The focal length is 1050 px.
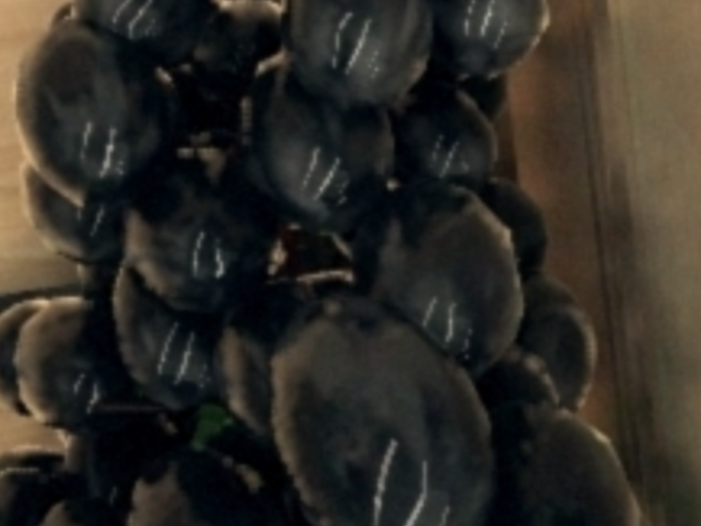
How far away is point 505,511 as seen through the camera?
3.80 inches

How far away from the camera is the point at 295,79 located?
4.99 inches

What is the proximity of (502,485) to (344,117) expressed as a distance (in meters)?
0.047

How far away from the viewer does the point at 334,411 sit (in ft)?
0.310

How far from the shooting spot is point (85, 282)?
17.3 cm

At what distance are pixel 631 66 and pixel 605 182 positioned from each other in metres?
0.026

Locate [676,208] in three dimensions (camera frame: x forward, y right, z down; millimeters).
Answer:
(134, 42, -7)

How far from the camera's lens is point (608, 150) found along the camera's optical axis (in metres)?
0.158

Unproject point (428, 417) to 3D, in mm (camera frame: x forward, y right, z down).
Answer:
(93, 7, 13)

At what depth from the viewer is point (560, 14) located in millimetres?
168

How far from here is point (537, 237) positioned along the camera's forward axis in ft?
0.541

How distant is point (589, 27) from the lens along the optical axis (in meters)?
0.155

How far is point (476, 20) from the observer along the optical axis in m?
0.128

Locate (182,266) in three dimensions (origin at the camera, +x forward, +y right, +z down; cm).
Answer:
(12.2, -1.9, 0.0)
